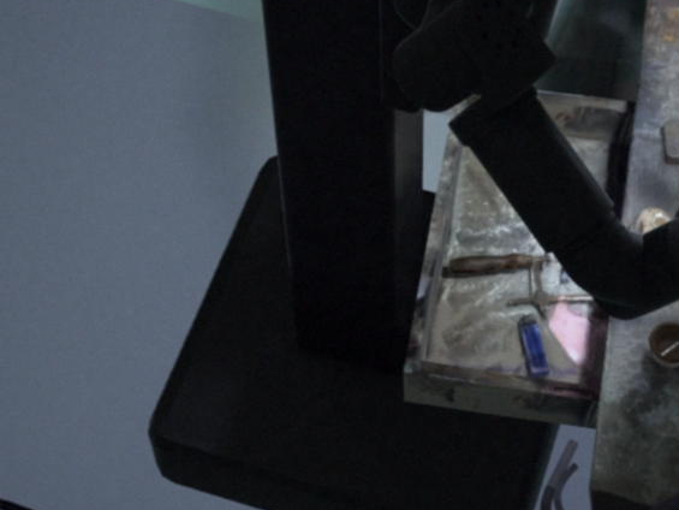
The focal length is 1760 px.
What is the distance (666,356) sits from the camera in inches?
86.26

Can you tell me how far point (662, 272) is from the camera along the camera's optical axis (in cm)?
176.1

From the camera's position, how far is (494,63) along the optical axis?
170.2 centimetres

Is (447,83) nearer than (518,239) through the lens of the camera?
Yes

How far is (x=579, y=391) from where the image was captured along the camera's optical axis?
222.5cm

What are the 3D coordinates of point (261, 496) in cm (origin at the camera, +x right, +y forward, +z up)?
(-12.1, 272.8, -37.2)

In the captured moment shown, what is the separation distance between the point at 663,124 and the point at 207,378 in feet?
2.708

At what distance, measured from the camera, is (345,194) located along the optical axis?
234.3 centimetres

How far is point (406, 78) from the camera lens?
1779mm

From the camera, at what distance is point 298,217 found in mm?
2430

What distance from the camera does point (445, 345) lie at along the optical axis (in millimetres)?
2343

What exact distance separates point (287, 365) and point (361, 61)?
774 mm

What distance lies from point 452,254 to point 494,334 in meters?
0.138

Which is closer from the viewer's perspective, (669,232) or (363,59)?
(669,232)

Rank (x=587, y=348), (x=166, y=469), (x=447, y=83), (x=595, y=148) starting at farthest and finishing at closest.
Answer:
(x=166, y=469)
(x=595, y=148)
(x=587, y=348)
(x=447, y=83)

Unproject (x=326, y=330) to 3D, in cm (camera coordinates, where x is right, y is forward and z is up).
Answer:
(-2.0, 267.6, -11.4)

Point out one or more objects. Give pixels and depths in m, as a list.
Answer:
- small brown cup (665, 331): 2.194 m
- pink paper scrap (566, 322): 2.354 m
- hoses (559, 472): 2.215 m
- blue lighter (537, 357): 2.316 m

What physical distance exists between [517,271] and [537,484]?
423 mm
